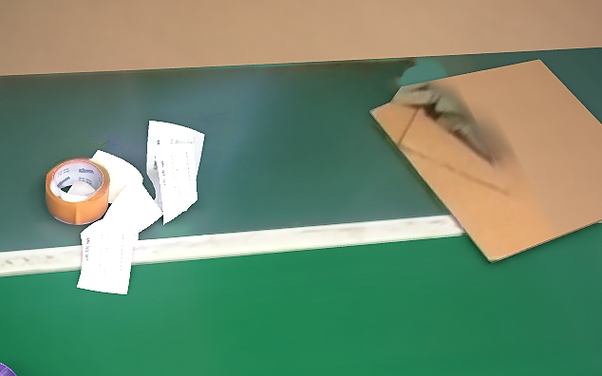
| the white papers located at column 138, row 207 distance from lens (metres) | 2.3 |
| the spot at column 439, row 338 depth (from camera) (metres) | 2.2 |
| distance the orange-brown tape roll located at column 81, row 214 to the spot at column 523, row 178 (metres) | 0.8 |
